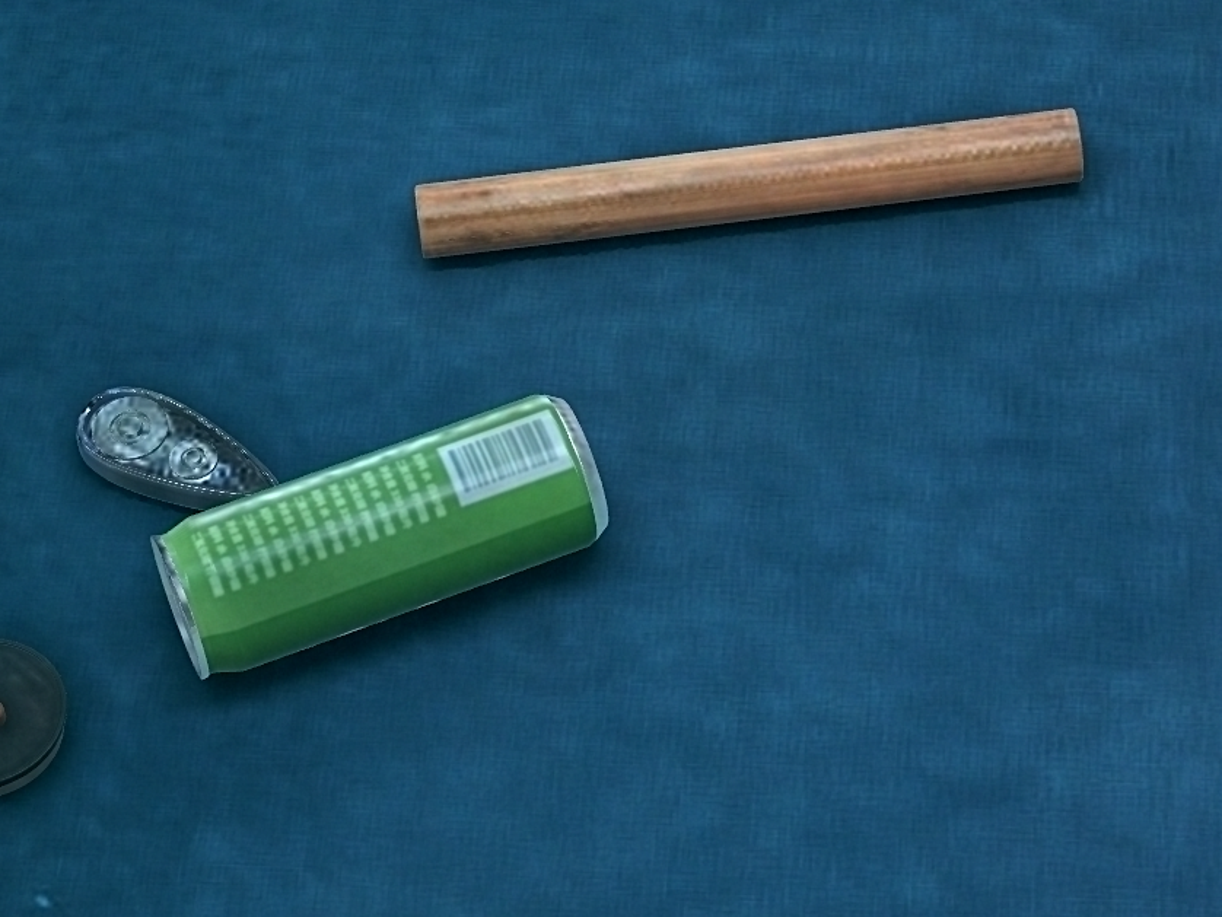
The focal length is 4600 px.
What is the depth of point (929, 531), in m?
1.580
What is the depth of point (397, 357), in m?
1.632
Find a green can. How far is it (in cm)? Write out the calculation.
Pixel: (406, 548)
Endpoints: (172, 609), (593, 460)
Size in the image = sqrt((593 - 172)^2 + (609 - 460)^2) = 447 px
Physical size ≈ 14.9 cm
Distance from the camera = focal length * physical size / size in the image = 4600 * 14.9 / 447 = 153.3 cm
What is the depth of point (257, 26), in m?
1.726
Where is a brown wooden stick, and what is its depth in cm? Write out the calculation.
Pixel: (829, 172)
Endpoints: (418, 222), (1081, 144)
Size in the image = sqrt((1081 - 418)^2 + (222 - 144)^2) = 668 px
Physical size ≈ 23.9 cm
Distance from the camera = focal length * physical size / size in the image = 4600 * 23.9 / 668 = 164.6 cm
